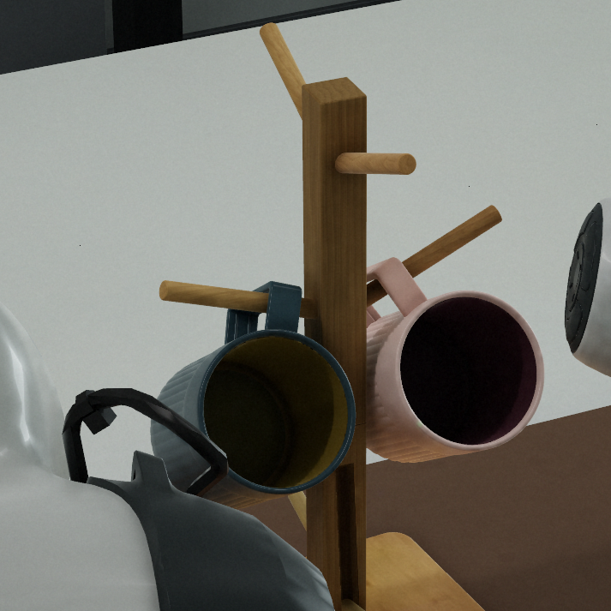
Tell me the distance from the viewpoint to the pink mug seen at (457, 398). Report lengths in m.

1.56 m, roughly.

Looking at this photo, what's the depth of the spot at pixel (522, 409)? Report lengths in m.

The spot at pixel (522, 409) sits about 1.49 m away.

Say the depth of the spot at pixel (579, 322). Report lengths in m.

Depth: 1.30 m.

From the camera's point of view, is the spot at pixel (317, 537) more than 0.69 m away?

yes

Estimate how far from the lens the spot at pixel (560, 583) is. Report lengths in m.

Around 1.64 m.

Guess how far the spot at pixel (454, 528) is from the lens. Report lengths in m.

It's about 1.68 m away.

